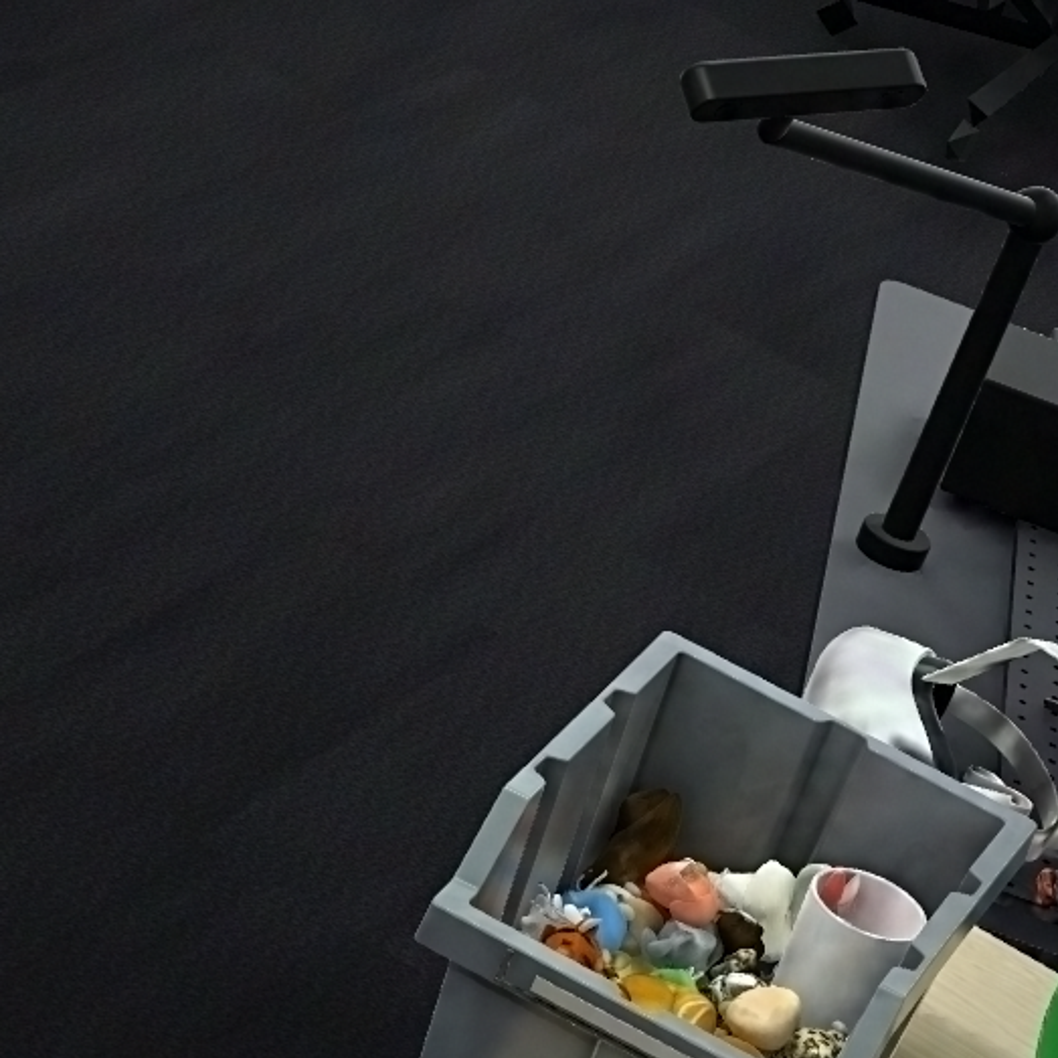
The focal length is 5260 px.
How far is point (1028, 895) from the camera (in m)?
3.64
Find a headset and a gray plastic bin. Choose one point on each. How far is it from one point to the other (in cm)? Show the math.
Headset: at (893, 704), depth ≈ 363.0 cm
Gray plastic bin: at (836, 779), depth ≈ 334.8 cm
Gap across the image ≈ 6.7 cm
Depth gap = 363.0 − 334.8 = 28.2 cm
Total distance = √(gap across the image² + depth gap²) = √(6.7² + 28.2²) = 29.0 cm
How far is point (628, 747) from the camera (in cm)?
331.4
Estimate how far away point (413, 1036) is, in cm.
485.5
